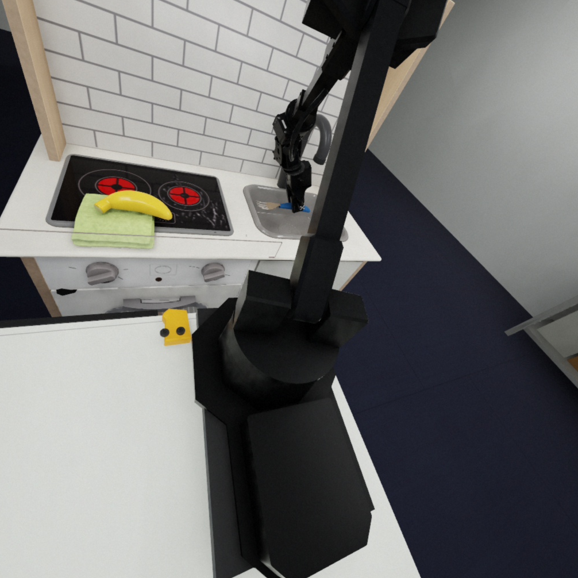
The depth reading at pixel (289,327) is 234 millimetres.
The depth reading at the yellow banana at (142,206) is 396 millimetres.
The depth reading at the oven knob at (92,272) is 380 millimetres.
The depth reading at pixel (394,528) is 299 millimetres.
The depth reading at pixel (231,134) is 555 millimetres.
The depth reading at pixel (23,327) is 264 millimetres.
